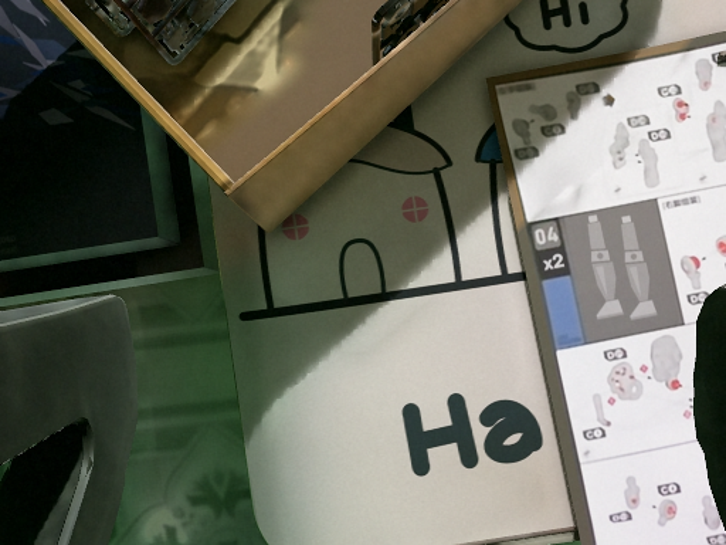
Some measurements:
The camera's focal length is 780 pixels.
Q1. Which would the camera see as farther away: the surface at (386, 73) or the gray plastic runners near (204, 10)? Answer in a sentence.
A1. Ranking the surface at (386, 73) and the gray plastic runners near (204, 10) by depth, the farther comes out as the gray plastic runners near (204, 10).

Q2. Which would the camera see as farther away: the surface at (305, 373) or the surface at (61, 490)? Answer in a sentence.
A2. Ranking the surface at (305, 373) and the surface at (61, 490) by depth, the farther comes out as the surface at (305, 373).

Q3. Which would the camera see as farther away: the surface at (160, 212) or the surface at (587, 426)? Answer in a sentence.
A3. Ranking the surface at (160, 212) and the surface at (587, 426) by depth, the farther comes out as the surface at (160, 212).

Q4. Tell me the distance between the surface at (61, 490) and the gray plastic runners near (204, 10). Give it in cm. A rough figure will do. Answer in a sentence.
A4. The real-world distance between the surface at (61, 490) and the gray plastic runners near (204, 10) is approximately 34 centimeters.

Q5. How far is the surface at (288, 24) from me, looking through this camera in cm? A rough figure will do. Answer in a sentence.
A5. The surface at (288, 24) appears at a camera distance of 38 centimeters.

